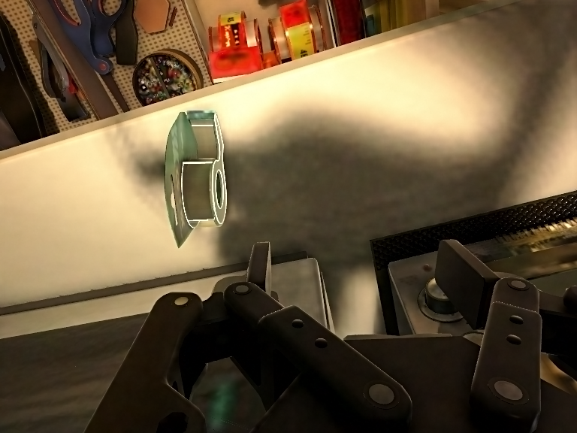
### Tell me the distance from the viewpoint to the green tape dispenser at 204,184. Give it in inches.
roughly 10.4 in

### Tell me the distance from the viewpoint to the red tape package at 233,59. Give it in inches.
roughly 15.0 in

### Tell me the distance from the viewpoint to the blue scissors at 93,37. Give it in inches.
roughly 17.0 in

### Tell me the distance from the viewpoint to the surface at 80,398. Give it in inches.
roughly 10.8 in

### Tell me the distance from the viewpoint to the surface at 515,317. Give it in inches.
roughly 3.6 in

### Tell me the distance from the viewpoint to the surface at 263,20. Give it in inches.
roughly 17.3 in

